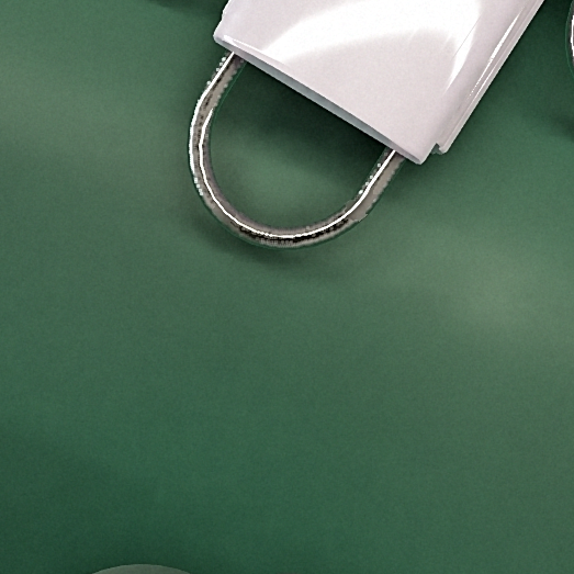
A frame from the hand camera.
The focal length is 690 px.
the spot at pixel (313, 493) / the handheld fan at (344, 11) distance	7.3 cm
the handheld fan at (344, 11) distance from lens	8.9 cm
camera depth of the spot at pixel (251, 561)	11.1 cm
viewer distance to the spot at pixel (25, 550)	11.1 cm
the spot at pixel (338, 352) distance from the spot at pixel (356, 374)	0.4 cm
lens-to-spot at pixel (338, 352) distance	11.3 cm
line length the spot at pixel (145, 541) to the spot at pixel (251, 561)	1.7 cm
